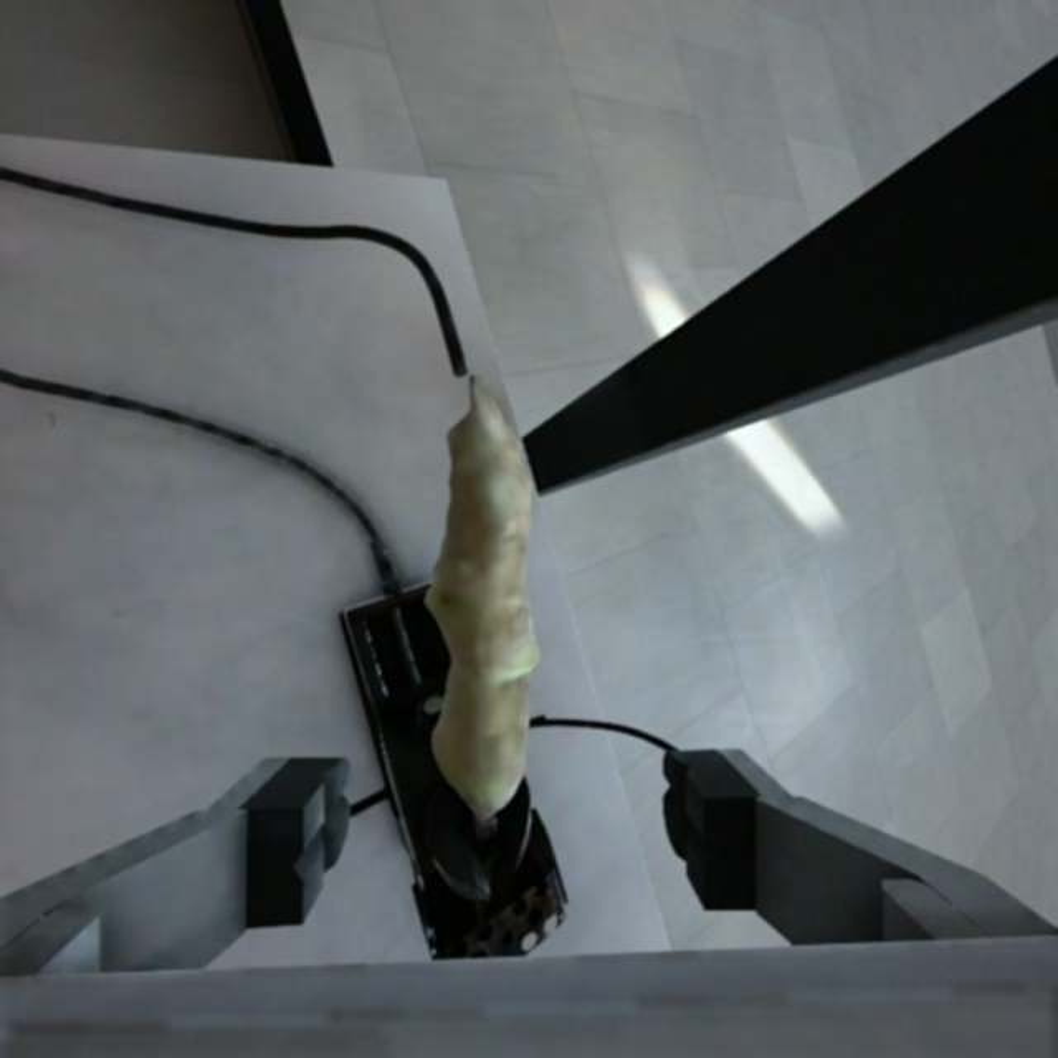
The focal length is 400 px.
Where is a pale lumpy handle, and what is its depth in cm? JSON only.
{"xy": [490, 599], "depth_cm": 14.9}
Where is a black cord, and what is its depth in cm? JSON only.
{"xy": [329, 232], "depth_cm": 19.9}
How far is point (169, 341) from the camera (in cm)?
22.7
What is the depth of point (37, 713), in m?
0.193
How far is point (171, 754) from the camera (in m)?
0.213
